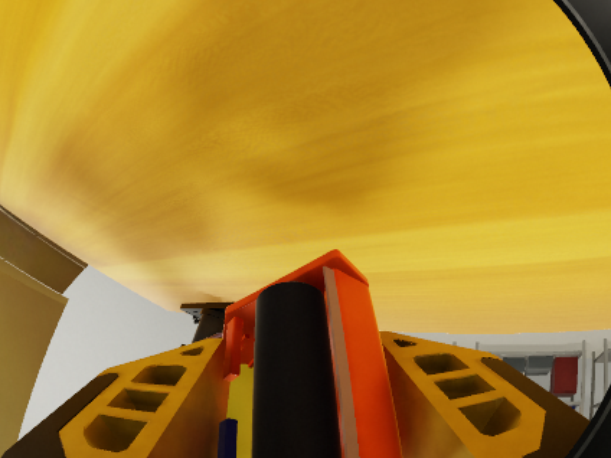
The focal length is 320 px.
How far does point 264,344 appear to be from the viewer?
6.9 cm

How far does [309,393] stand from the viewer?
0.192 feet

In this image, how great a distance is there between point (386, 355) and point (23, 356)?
29.29 inches

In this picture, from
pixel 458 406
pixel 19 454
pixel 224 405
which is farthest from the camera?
pixel 224 405

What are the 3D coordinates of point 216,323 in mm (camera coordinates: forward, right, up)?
(456, -132, -141)

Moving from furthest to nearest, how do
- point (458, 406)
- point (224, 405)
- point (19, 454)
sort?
point (224, 405), point (458, 406), point (19, 454)

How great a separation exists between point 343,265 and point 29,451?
0.079 m

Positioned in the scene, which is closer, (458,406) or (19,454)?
(19,454)

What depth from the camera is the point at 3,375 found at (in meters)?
0.401

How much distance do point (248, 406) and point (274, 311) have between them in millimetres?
53

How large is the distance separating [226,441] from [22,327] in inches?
27.79

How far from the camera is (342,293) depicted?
77 mm

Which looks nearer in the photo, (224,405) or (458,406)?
(458,406)

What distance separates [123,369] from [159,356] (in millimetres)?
11

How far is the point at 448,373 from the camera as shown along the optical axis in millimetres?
60

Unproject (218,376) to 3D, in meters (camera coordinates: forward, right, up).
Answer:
(0.079, -0.023, -0.040)

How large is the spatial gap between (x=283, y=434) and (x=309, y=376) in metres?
0.014

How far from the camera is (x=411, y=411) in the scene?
59 millimetres

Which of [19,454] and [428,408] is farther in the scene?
[428,408]

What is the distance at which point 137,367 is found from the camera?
6.5 centimetres

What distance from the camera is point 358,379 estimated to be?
0.197ft

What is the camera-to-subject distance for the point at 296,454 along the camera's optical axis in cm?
4.9

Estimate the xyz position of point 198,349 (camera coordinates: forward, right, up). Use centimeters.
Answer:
(8.0, -2.9, -3.3)
